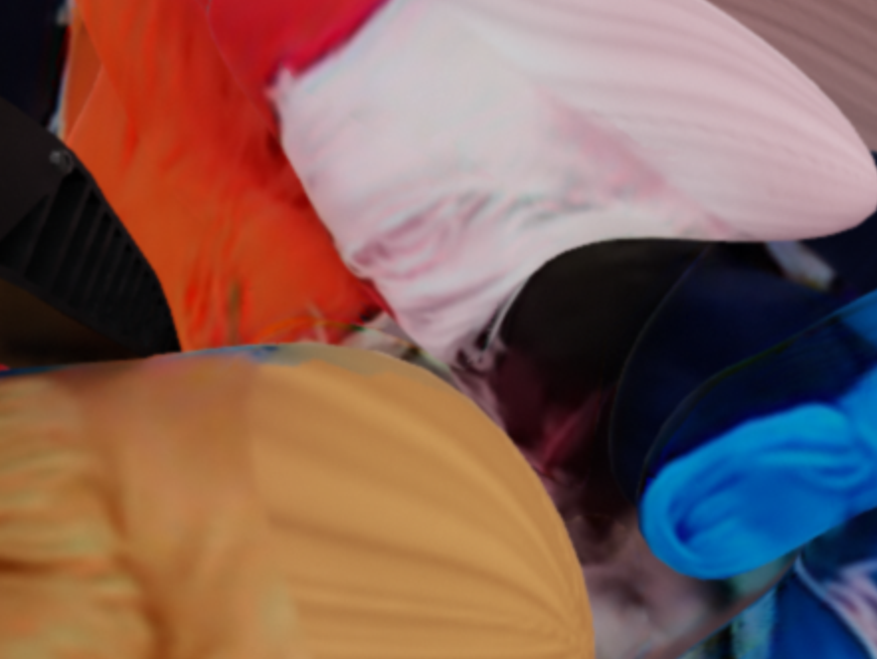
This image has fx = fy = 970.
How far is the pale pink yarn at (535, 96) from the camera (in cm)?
30.0
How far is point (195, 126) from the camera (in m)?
0.376
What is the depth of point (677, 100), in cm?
26.5
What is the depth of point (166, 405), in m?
0.148
